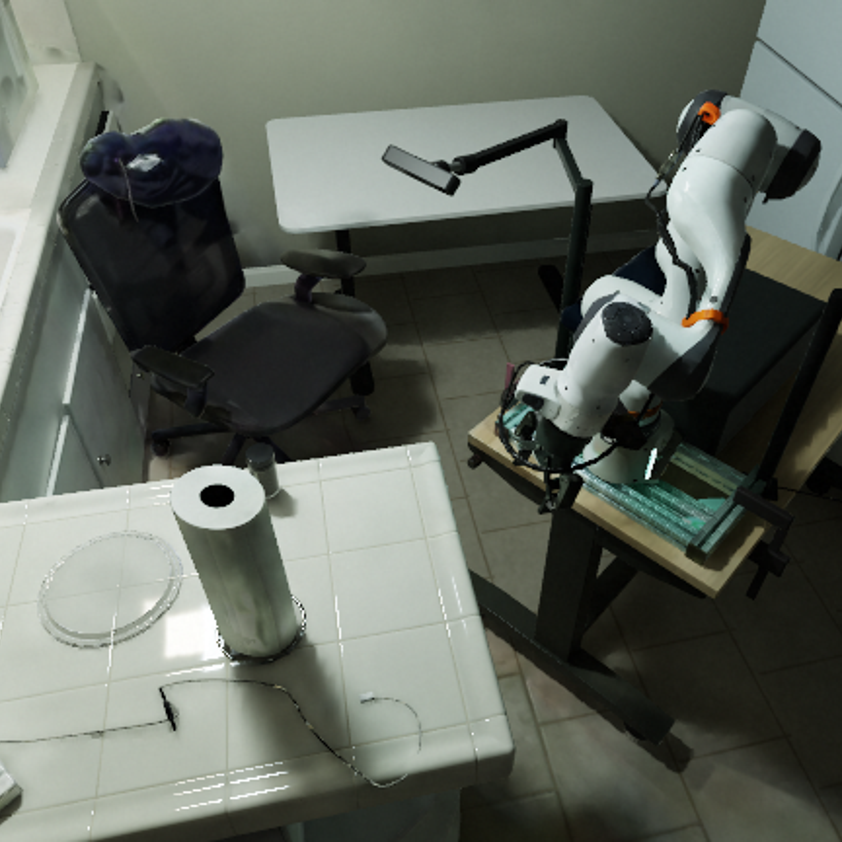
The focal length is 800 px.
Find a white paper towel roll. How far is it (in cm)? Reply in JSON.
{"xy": [236, 564], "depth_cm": 95.8}
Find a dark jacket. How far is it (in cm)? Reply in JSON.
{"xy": [151, 154], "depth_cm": 190.3}
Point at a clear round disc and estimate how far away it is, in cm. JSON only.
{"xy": [73, 607], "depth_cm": 114.5}
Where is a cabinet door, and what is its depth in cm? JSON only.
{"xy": [102, 400], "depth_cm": 212.5}
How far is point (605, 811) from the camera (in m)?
1.860
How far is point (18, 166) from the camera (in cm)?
209.7
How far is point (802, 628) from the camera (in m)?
2.220
